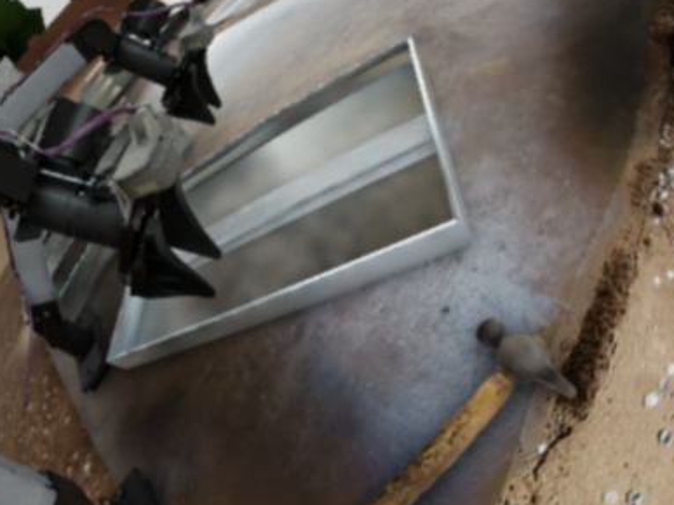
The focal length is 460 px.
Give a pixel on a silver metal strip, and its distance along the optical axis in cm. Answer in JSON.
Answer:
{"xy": [356, 164], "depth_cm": 59.3}

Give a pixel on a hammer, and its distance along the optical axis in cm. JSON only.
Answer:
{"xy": [528, 364], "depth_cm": 31.0}

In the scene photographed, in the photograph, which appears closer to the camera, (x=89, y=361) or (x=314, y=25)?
(x=89, y=361)

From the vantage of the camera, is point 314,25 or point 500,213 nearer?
point 500,213

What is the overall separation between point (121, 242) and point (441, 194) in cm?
33.4

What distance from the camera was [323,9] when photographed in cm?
106.9

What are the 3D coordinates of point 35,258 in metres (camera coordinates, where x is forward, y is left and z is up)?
(0.655, 0.509, -0.013)

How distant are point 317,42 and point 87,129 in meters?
0.764

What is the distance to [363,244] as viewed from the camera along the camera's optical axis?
52.1cm

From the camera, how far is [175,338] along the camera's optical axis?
58.6 centimetres

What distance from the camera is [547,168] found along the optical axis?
0.424 m

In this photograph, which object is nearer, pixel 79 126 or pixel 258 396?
pixel 79 126

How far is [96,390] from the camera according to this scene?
72.0 centimetres

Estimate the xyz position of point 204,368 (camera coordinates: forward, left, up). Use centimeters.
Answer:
(57.3, 17.5, -15.3)

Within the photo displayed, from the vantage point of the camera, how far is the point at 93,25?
576 millimetres

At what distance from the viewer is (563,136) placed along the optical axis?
0.431 meters

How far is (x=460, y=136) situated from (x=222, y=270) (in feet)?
1.274

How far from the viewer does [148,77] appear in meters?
0.666

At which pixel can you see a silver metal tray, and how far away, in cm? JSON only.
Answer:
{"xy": [434, 223], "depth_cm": 47.4}

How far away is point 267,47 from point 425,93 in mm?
757
